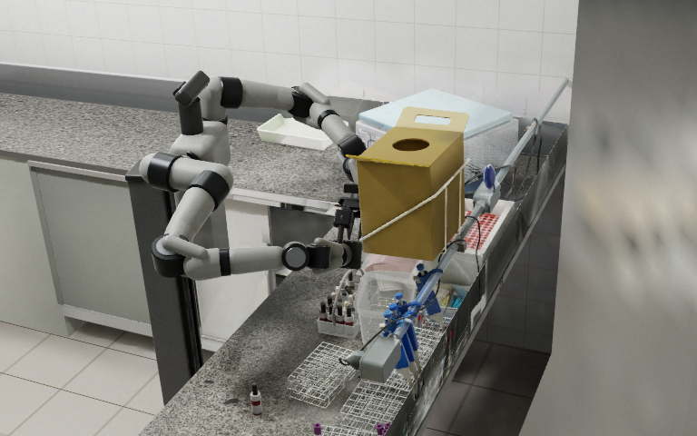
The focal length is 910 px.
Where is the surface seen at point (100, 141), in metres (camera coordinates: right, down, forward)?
(-0.996, -0.308, 3.662)

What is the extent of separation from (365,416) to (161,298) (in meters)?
0.820

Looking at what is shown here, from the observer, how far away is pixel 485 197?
92.59 inches

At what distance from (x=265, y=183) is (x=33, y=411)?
1.302m

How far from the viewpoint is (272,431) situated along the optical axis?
206.5 centimetres

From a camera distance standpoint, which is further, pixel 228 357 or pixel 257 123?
pixel 257 123

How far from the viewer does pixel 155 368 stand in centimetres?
375.0

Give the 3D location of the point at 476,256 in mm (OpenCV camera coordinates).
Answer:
(329, 100, 2358)

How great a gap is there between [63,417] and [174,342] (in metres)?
1.057

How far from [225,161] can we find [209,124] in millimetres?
107

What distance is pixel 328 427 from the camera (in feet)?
6.558

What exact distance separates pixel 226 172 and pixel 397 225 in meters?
0.501

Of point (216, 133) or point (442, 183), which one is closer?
point (442, 183)

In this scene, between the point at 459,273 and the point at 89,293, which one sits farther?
the point at 89,293

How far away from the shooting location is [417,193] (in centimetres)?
194.8

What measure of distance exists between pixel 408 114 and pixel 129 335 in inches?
88.14

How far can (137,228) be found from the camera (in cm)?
253.2

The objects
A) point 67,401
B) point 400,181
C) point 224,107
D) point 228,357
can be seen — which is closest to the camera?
point 400,181

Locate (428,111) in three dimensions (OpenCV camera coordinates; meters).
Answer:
(0.191, -0.253, 2.164)

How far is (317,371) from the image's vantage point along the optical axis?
2259 millimetres

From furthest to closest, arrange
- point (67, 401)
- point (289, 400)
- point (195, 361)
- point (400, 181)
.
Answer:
point (67, 401) > point (195, 361) > point (289, 400) > point (400, 181)

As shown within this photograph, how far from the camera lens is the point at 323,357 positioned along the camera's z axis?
2220 millimetres

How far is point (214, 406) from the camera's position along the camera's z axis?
7.055 feet
